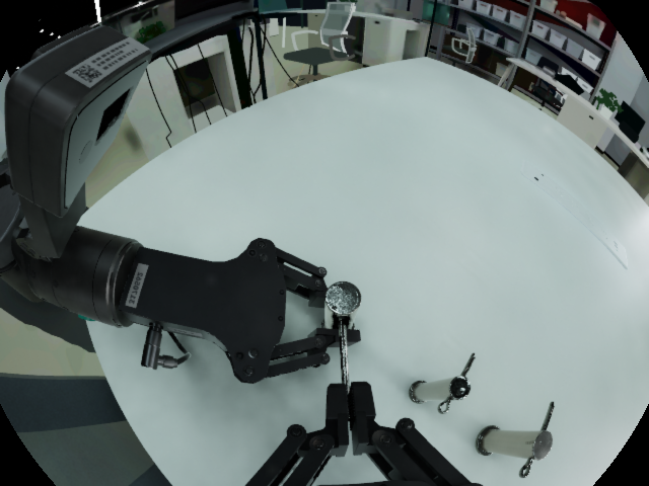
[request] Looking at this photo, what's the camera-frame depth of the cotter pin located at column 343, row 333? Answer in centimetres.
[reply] 12.4
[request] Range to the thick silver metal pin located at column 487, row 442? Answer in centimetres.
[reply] 11.2
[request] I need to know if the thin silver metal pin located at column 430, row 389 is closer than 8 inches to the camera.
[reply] Yes.
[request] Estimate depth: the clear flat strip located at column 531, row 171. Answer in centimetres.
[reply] 30.8
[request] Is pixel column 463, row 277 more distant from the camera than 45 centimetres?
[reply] No.
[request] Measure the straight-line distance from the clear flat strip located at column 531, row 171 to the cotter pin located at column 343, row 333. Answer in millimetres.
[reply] 423
